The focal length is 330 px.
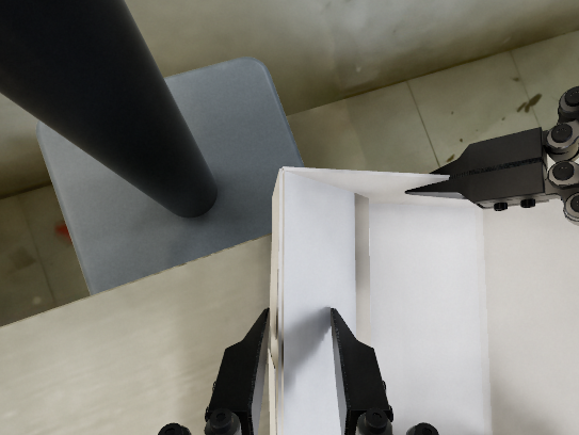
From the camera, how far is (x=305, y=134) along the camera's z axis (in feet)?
3.71

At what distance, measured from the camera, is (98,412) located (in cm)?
17.0

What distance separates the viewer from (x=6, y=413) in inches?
6.57

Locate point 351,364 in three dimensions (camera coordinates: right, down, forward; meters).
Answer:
(0.022, 0.051, 0.109)

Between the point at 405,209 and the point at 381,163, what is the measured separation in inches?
38.51

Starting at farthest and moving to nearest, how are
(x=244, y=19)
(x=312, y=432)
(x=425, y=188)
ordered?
(x=244, y=19), (x=425, y=188), (x=312, y=432)

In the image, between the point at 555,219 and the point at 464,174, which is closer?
the point at 464,174

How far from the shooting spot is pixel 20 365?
0.17 metres

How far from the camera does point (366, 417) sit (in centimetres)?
8.5

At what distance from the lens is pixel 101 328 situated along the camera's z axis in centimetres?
17.8

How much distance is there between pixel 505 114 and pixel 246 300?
1.37 meters

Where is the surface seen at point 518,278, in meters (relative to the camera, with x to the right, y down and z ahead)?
(0.135, 0.037, 0.185)

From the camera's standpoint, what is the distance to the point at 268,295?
188 mm

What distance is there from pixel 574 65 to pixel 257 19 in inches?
47.04

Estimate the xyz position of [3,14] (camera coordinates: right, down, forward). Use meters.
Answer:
(-0.157, -0.111, 0.201)

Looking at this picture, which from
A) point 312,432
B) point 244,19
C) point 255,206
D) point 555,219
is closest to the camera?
point 312,432

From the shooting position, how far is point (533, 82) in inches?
48.75

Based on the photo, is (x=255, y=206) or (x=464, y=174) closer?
(x=464, y=174)

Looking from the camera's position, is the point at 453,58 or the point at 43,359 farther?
the point at 453,58

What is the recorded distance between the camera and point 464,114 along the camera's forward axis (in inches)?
46.91

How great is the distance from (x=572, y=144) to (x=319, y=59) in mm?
1209

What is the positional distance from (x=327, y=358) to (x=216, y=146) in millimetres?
737

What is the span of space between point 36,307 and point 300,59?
3.756ft
